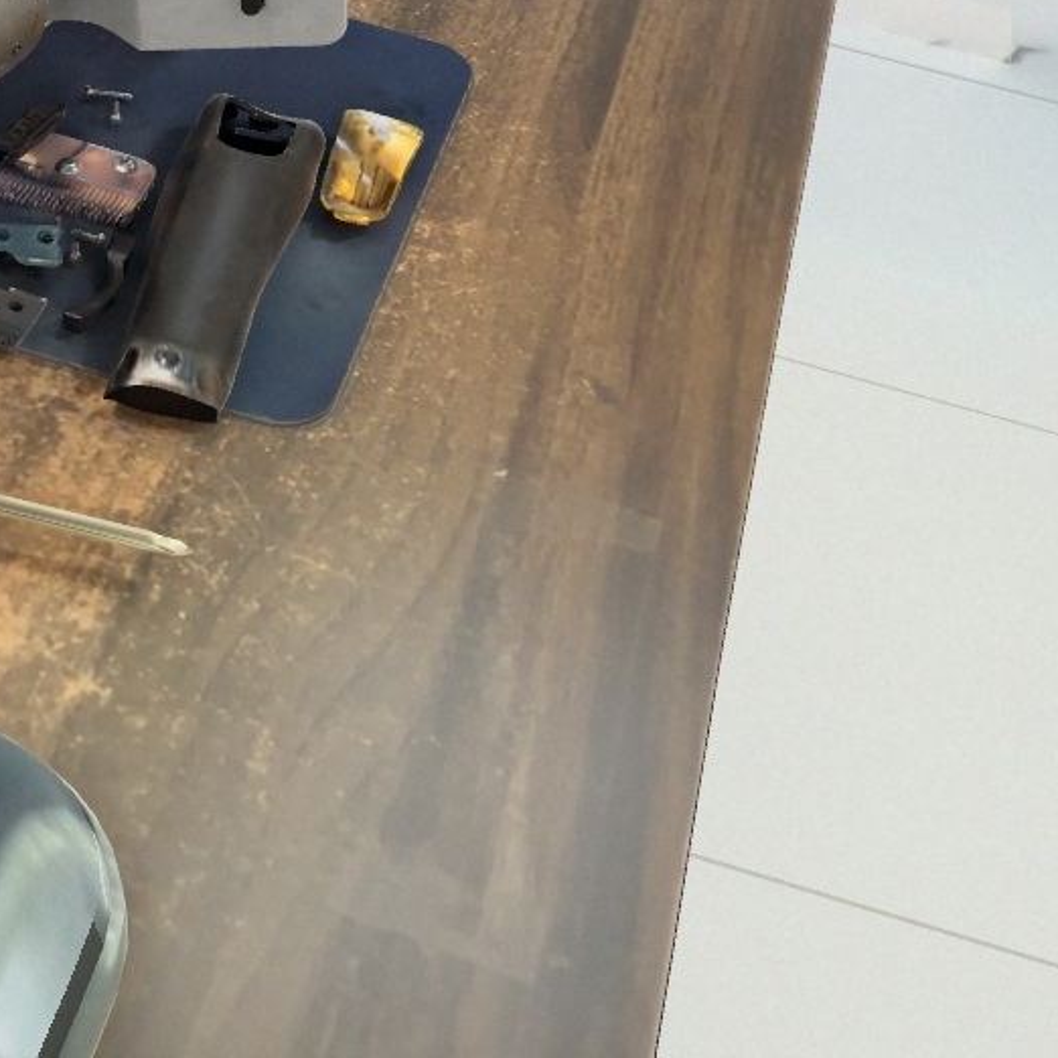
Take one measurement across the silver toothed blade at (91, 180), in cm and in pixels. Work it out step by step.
Real size ≈ 4.7 cm
Opposite edges: (2, 160), (147, 194)
Size in the image = √((147 - 2)² + (194 - 160)²) = 149 px
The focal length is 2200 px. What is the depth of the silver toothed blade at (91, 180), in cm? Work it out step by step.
Distance = focal length × real size / size in the image = 2200 × 4.7 / 149 = 69.4 cm
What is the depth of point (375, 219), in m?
0.684
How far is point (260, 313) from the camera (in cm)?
64.9
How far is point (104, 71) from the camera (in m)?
0.738
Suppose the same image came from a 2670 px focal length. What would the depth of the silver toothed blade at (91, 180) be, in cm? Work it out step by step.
Distance = focal length × real size / size in the image = 2670 × 4.7 / 149 = 84.2 cm
